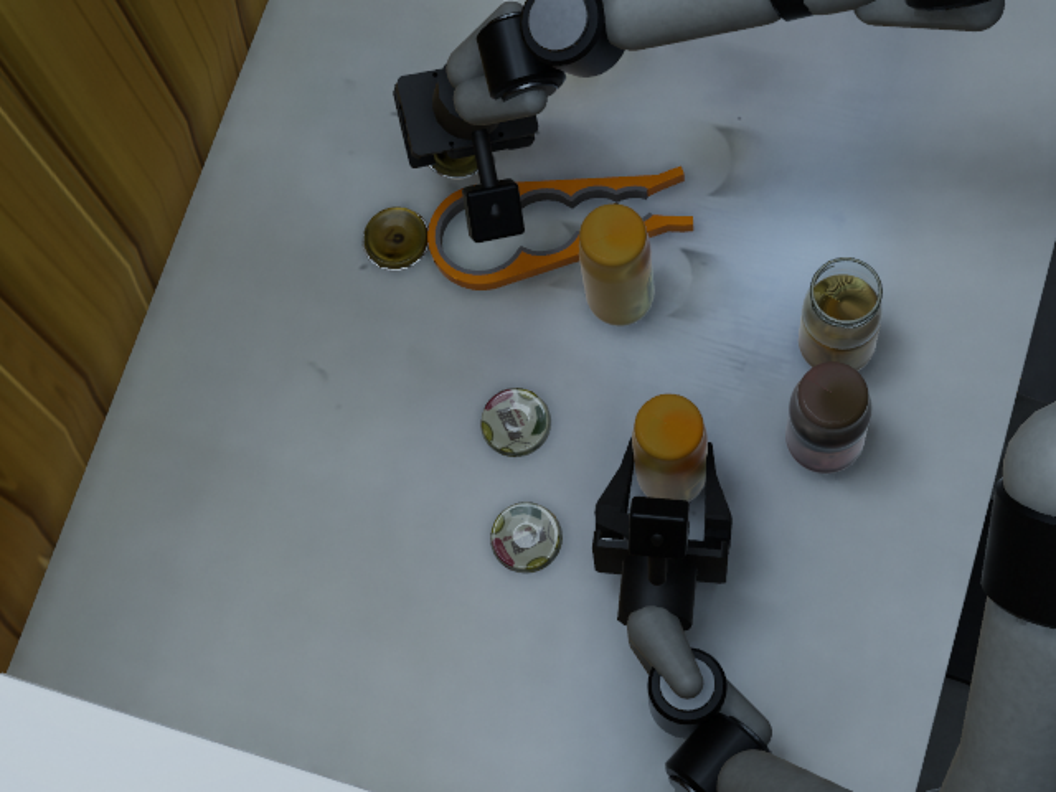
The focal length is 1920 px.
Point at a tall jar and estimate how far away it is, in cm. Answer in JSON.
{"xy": [604, 263], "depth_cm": 147.4}
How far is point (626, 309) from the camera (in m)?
1.56
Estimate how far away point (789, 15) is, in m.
1.30
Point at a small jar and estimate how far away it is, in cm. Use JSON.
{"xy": [820, 413], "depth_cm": 144.0}
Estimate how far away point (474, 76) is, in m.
1.44
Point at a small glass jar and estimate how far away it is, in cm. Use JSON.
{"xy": [845, 317], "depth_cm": 149.2}
